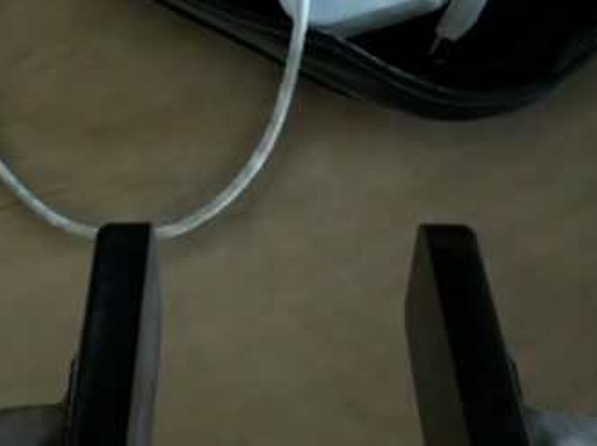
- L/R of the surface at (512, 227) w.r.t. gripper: right
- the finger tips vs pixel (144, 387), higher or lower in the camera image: higher
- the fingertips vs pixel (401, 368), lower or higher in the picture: higher
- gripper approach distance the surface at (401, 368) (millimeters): 49
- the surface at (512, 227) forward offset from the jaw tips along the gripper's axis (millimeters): 70
